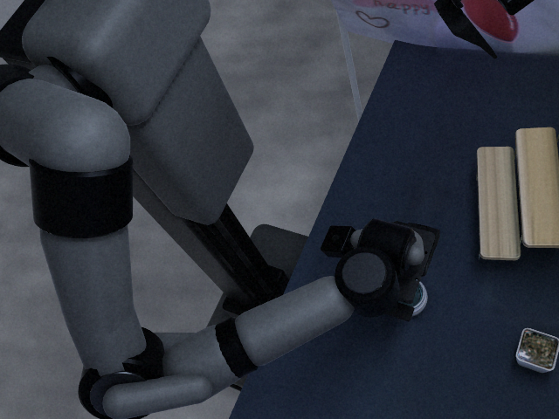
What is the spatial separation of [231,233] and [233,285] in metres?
0.174

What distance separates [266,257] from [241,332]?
1.034 metres

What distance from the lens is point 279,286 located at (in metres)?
1.483

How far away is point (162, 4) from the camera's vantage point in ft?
1.895

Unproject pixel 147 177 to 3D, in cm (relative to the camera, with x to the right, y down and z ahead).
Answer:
(-18.8, -4.5, 77.3)

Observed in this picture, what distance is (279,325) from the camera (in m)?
0.574

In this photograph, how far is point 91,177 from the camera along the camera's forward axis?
0.451 meters

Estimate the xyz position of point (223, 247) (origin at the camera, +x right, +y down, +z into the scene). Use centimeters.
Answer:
(-11.8, 7.9, 113.8)

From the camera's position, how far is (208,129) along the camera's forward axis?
2.524ft

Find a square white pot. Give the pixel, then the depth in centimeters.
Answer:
[534,350], 76.3 centimeters

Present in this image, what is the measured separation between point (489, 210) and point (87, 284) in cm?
61.8

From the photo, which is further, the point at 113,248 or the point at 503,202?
the point at 503,202

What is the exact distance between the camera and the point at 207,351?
0.576 meters

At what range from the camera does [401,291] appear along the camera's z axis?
707 mm

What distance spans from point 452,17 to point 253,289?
0.884 metres

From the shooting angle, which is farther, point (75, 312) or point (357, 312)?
point (357, 312)

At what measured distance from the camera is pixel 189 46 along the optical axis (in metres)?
0.638

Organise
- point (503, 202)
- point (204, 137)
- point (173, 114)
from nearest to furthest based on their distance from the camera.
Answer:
1. point (173, 114)
2. point (204, 137)
3. point (503, 202)
